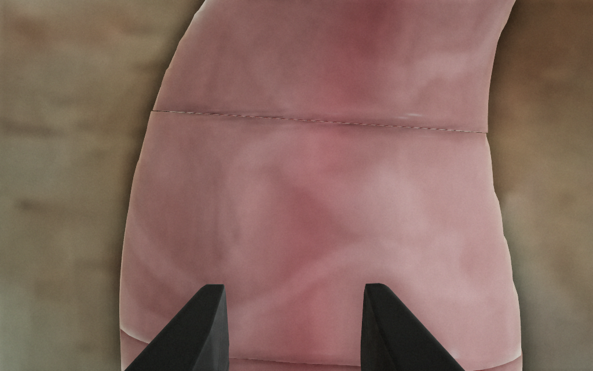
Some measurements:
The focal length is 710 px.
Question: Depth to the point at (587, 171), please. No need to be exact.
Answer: I'd say 16 centimeters.

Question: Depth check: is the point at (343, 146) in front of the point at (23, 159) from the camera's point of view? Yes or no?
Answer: yes

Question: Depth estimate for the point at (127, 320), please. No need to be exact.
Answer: Close to 15 centimeters.

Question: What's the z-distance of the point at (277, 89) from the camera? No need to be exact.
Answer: Its depth is about 13 centimeters.

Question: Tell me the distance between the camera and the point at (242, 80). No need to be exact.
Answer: 13 centimeters or so.

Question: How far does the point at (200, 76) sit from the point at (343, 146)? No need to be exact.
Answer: Roughly 3 centimeters in a straight line.

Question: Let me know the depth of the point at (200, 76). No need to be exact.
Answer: It's about 14 centimeters away.

